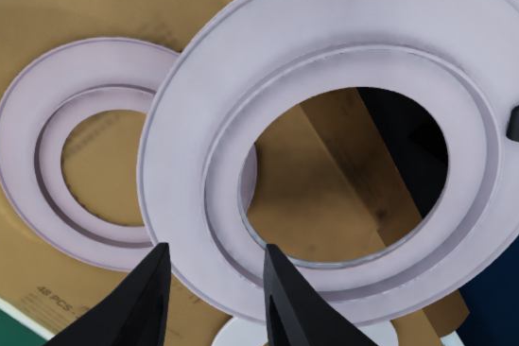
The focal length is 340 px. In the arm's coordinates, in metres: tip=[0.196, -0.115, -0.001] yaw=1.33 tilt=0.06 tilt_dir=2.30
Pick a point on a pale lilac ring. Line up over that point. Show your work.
Pale lilac ring: at (336, 40)
Going straight down, the gripper lands at: (215, 173)
Error right in the image ≈ 0.047 m
Error up in the image ≈ 0.059 m
Image right, in the arm's axes = (cos(yaw), sin(yaw)) = (cos(1.33), sin(1.33)) = (0.238, 0.971)
Image up, in the arm's axes = (-sin(yaw), cos(yaw)) = (-0.971, 0.238)
Move = error right * image right + error up * image up = 0.047 * (0.238, 0.971) + 0.059 * (-0.971, 0.238) = (-0.046, 0.060) m
New position = tip + move = (0.196, -0.115) + (-0.046, 0.060) = (0.150, -0.055) m
Distance to move = sqrt((-0.046)^2 + 0.060^2) = 0.076 m
Lined up before moving (within 0.02 m)? 0.076 >= 0.02, so no
